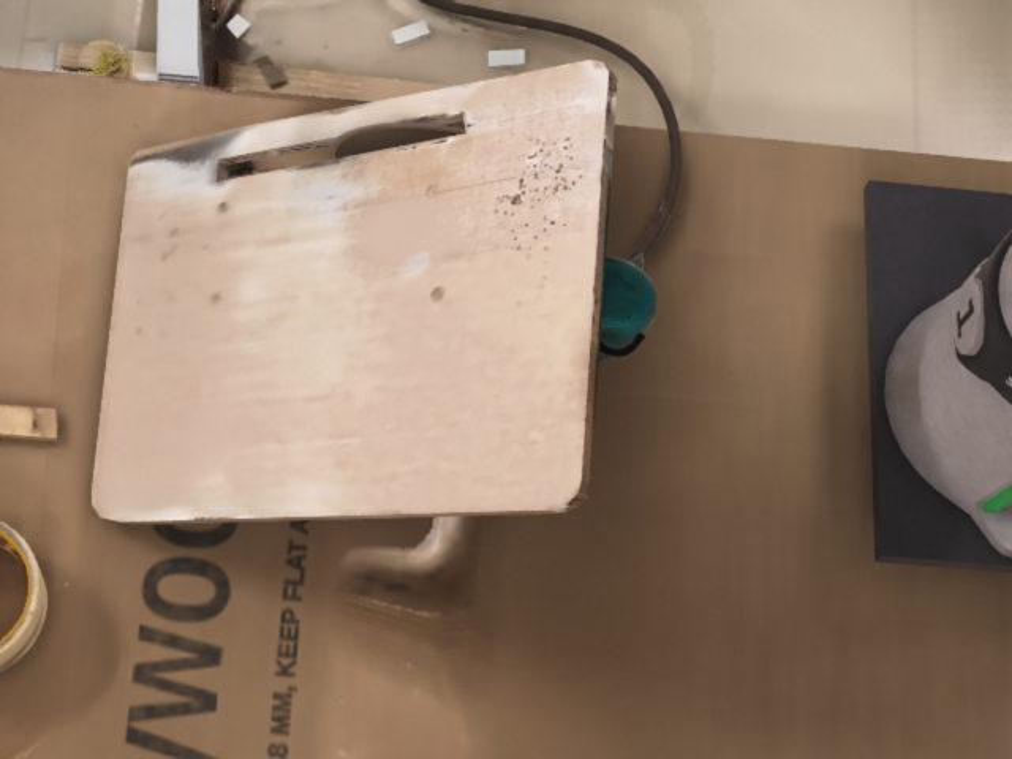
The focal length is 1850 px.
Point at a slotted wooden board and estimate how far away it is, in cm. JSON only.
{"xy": [481, 324], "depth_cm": 90.9}
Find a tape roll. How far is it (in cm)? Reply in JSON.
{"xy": [10, 647], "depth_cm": 97.4}
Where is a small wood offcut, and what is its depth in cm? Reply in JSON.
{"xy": [24, 427], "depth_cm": 104.8}
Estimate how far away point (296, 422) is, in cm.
96.3
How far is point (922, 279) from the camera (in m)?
1.11
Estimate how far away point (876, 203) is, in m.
1.13
